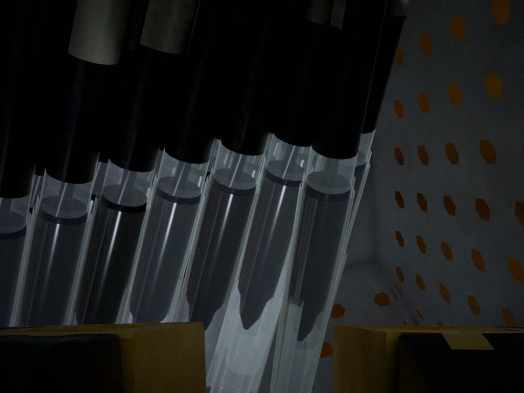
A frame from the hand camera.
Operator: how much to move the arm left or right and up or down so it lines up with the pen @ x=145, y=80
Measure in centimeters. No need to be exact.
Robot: Left 2 centimeters, up 5 centimeters
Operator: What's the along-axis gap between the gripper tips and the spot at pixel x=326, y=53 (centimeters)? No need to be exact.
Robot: About 1 centimeter
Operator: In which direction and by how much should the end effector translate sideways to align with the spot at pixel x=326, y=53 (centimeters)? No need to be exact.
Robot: Right 1 centimeter
